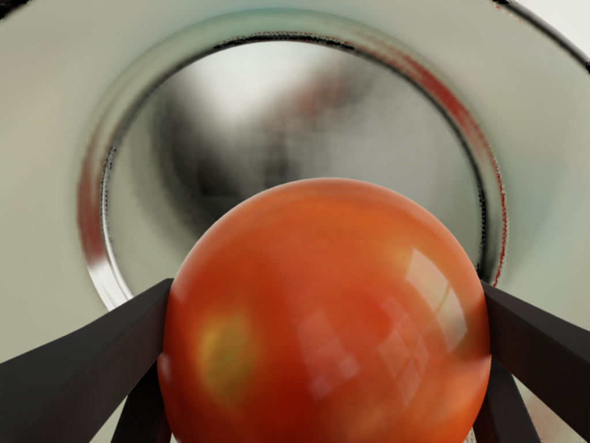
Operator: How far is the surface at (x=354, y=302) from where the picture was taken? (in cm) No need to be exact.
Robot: 8 cm
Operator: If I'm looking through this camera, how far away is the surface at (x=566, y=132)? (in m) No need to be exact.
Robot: 0.21 m
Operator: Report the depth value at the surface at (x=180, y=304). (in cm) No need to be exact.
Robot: 10 cm
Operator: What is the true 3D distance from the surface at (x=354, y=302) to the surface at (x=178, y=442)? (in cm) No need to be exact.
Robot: 4 cm
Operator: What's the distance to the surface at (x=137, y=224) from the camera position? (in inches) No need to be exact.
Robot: 14 in
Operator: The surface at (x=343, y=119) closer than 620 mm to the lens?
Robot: Yes
